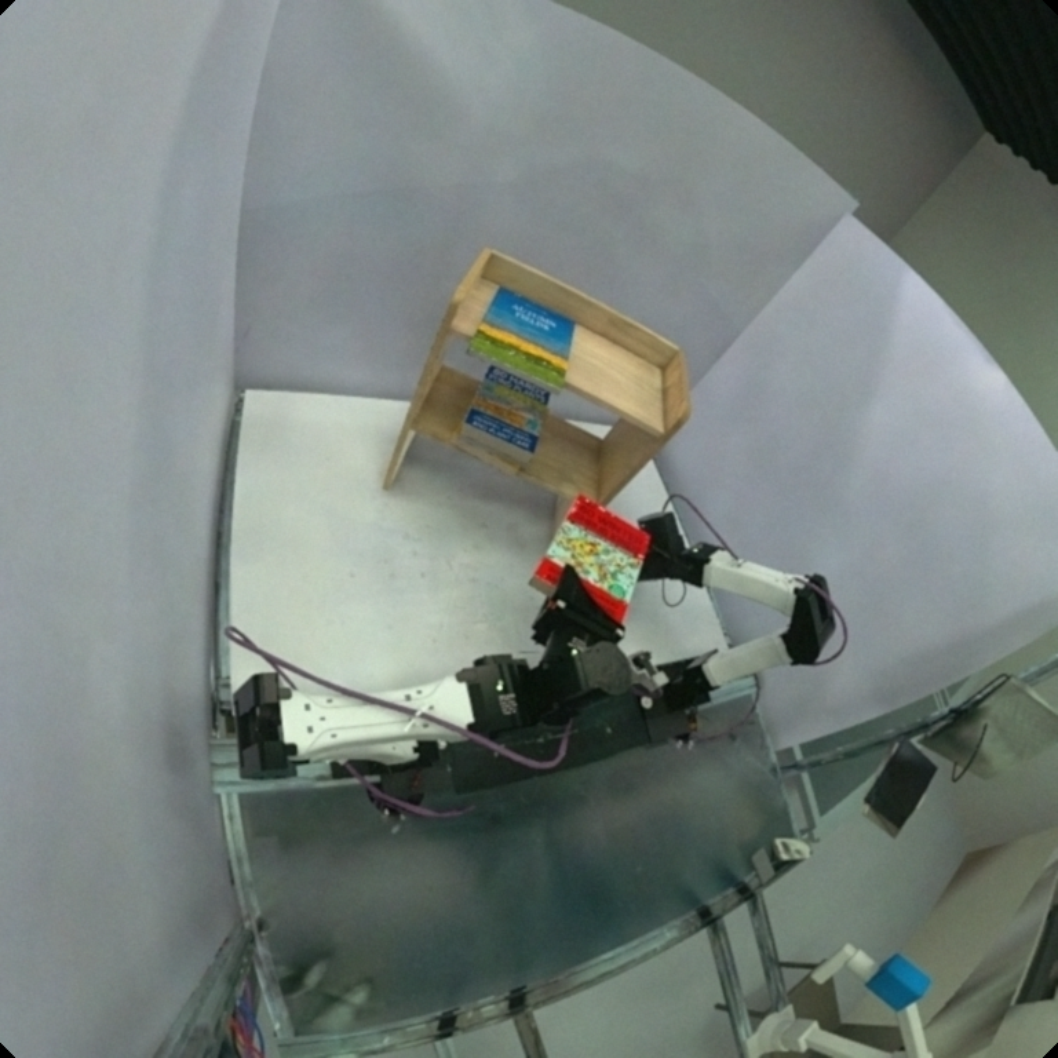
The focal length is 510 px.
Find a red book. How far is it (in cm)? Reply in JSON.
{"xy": [588, 531], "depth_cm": 73.4}
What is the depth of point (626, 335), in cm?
84.7
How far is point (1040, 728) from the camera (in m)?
0.484
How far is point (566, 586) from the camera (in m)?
0.641
